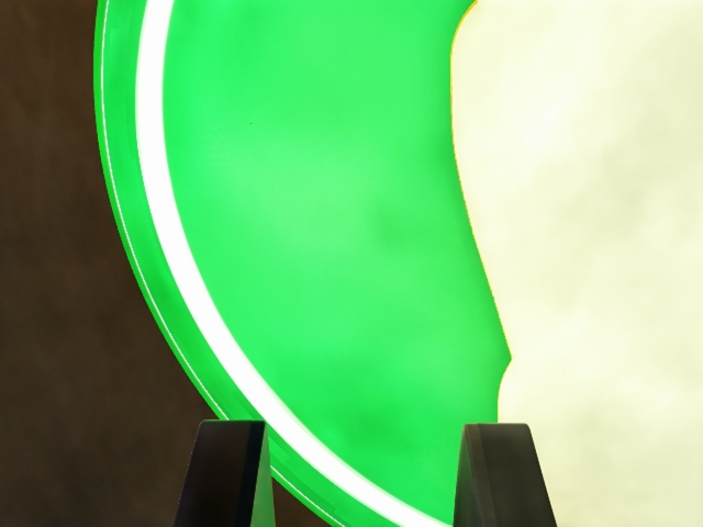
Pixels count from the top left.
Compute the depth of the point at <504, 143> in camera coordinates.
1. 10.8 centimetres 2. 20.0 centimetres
1

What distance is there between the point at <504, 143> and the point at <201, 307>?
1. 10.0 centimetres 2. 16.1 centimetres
1

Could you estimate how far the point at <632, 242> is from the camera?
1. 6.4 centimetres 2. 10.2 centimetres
2

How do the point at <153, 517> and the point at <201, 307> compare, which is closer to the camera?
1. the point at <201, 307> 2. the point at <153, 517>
1

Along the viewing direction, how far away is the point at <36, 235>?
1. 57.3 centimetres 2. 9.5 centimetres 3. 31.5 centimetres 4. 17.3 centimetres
3

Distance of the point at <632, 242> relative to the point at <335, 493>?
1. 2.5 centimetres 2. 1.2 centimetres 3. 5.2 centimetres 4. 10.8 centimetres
4

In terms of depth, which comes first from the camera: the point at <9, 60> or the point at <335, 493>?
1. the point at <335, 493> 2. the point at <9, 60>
1

